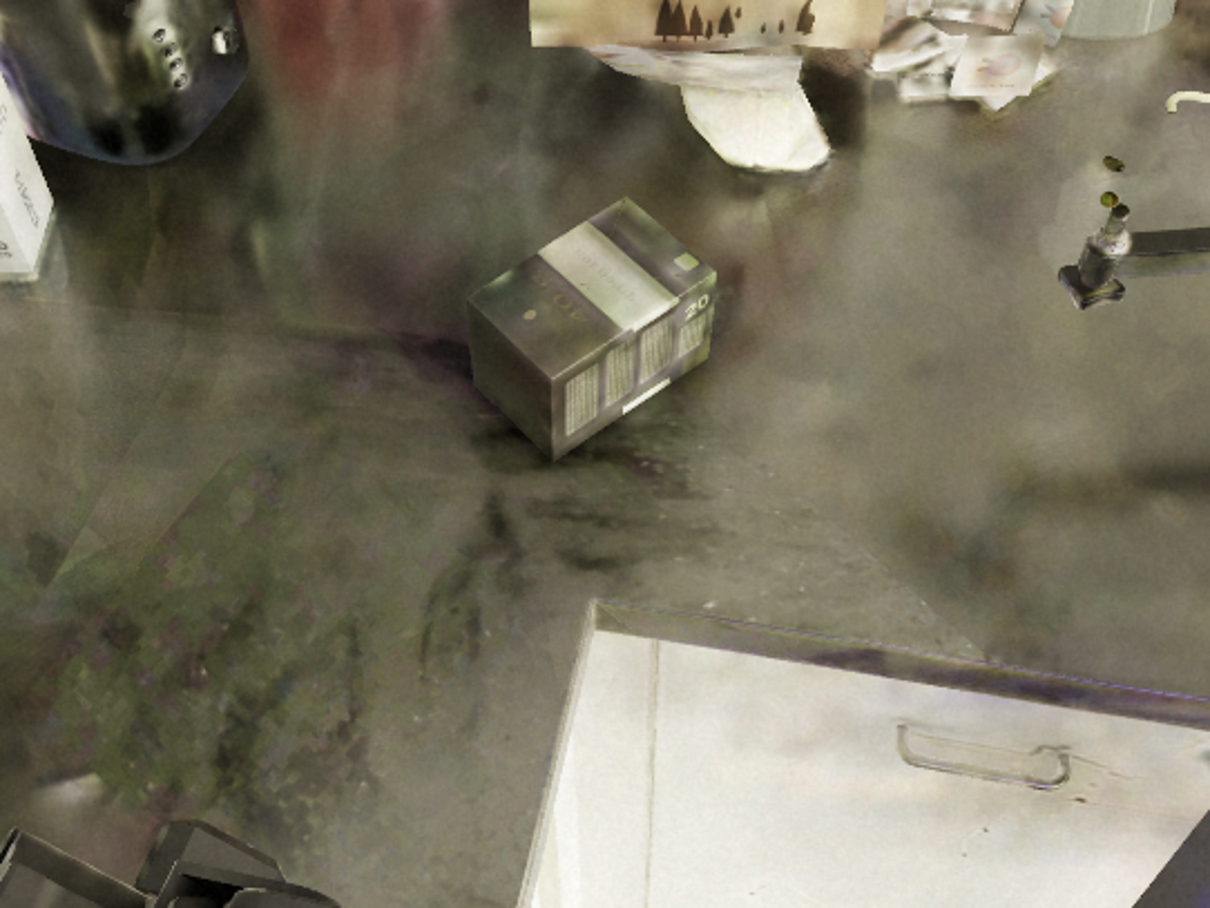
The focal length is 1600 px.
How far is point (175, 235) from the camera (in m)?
1.15
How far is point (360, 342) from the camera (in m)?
1.08
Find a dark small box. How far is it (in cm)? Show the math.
Location: (619, 273)
Endpoints: (485, 396), (696, 254)
Size in pixels = √((696 - 485)² + (396 - 254)²) = 254 px
Actual size ≈ 16.1 cm
Depth = focal length · actual size / size in pixels = 1600 · 16.1 / 254 = 101.4 cm
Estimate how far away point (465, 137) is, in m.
1.18
